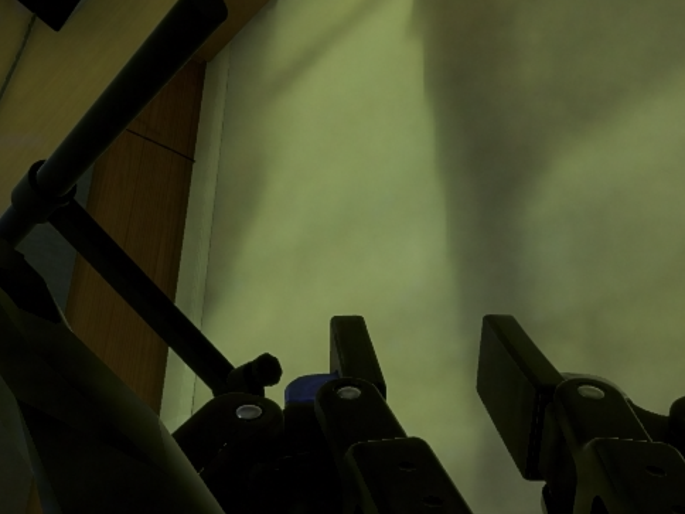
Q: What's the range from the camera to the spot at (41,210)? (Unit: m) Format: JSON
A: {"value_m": 0.557}
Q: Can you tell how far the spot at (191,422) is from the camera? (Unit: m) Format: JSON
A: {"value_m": 0.111}
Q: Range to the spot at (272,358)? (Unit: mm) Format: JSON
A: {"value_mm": 595}
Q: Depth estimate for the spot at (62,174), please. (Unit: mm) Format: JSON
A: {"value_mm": 528}
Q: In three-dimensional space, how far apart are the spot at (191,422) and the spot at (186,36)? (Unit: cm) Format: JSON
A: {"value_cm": 35.3}
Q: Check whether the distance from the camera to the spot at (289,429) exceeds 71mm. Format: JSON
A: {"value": true}
